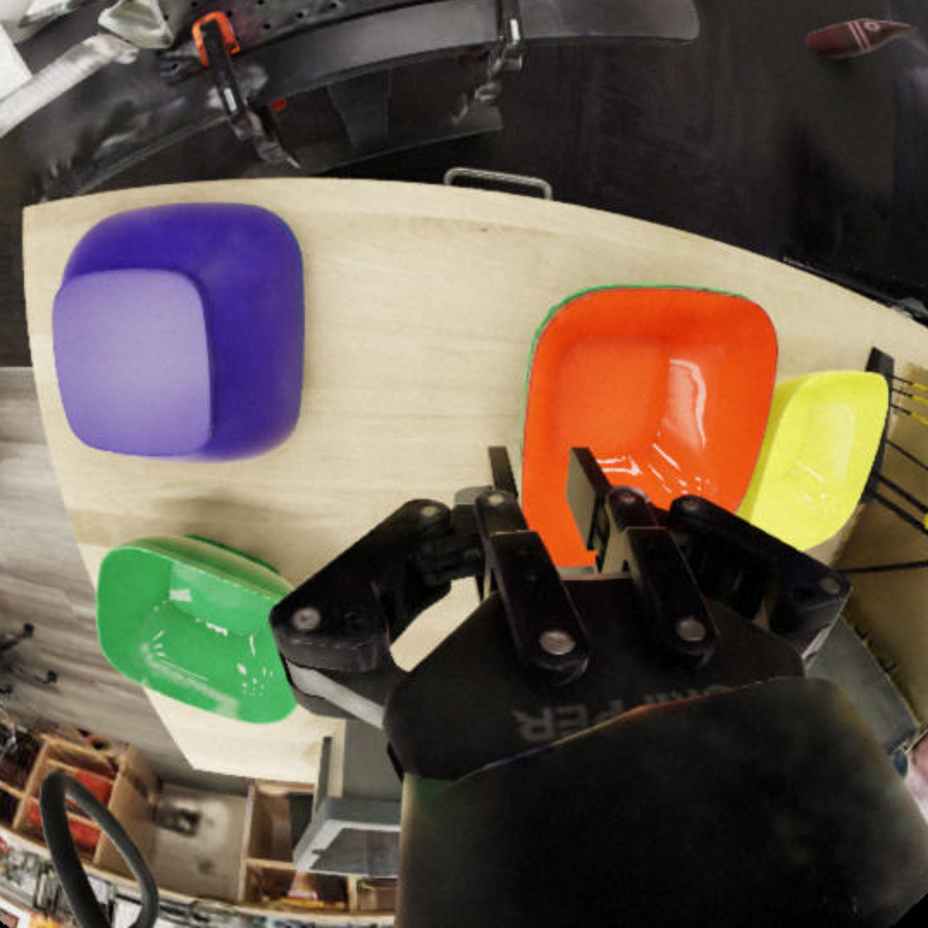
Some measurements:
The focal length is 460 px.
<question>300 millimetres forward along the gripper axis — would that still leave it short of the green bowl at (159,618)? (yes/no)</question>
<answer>no</answer>
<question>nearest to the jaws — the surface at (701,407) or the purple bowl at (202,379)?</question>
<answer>purple bowl at (202,379)</answer>
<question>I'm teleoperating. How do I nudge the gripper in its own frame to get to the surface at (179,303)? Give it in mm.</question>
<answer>left 180, then up 62, then forward 68</answer>
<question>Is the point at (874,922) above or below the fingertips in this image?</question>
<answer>below</answer>
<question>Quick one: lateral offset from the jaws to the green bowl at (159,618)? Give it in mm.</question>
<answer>left 325</answer>
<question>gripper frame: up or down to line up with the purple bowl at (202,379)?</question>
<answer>up</answer>
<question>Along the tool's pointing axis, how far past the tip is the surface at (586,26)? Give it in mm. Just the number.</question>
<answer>205</answer>
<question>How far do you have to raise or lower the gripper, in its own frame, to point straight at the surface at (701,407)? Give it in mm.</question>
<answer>down 30</answer>
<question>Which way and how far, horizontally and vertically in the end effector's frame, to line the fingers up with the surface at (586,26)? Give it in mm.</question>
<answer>right 74, then up 283</answer>
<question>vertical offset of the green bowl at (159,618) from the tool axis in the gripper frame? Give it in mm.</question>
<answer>down 238</answer>
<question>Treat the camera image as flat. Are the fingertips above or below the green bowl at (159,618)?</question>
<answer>above</answer>
